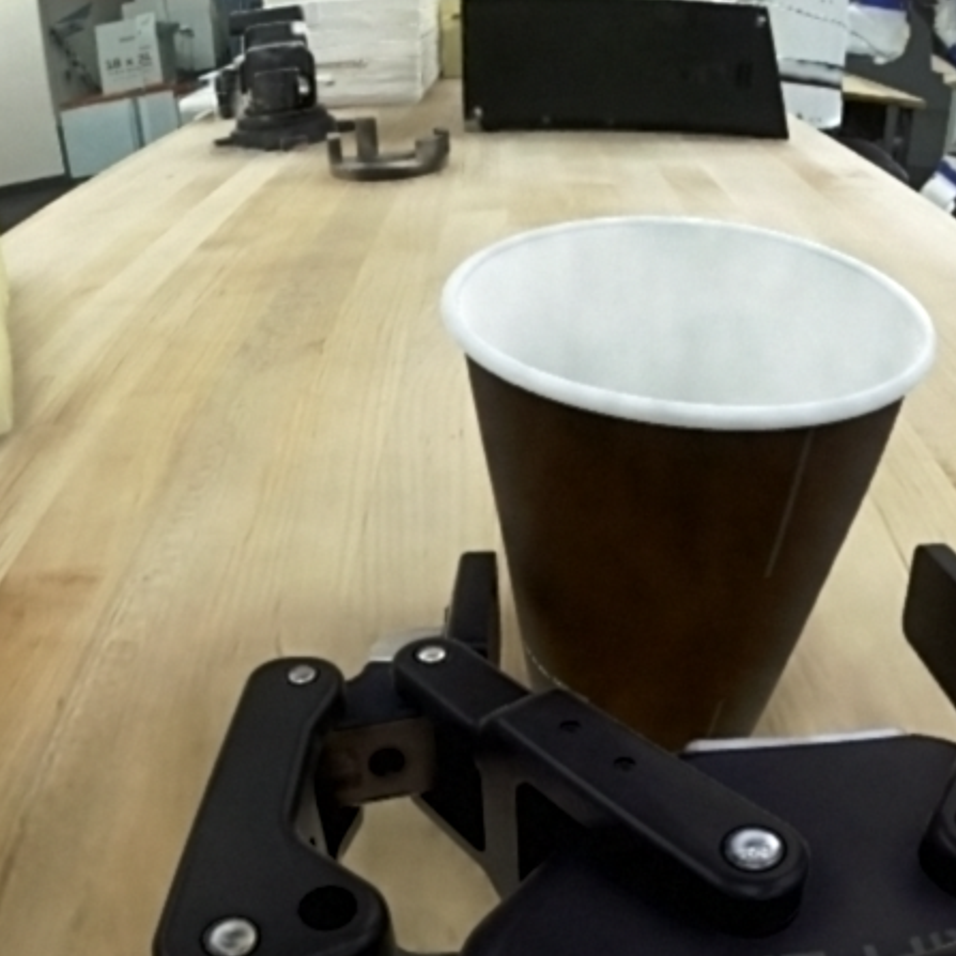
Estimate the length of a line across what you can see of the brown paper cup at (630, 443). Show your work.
Physical span ~ 10.9 cm
Opposite edges: (525, 662), (737, 224)
Span in pixels = sqrt((737 - 525)**2 + (662 - 224)**2) = 487 px
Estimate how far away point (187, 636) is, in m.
0.215
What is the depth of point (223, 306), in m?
0.410
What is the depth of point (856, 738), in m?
0.097
